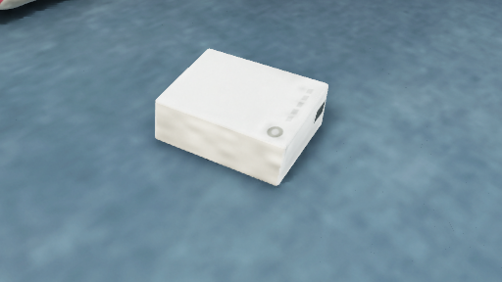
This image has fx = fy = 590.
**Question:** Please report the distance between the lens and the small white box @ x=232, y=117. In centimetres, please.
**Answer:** 27.9 cm

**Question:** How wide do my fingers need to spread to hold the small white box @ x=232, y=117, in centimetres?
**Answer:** 7.4 cm

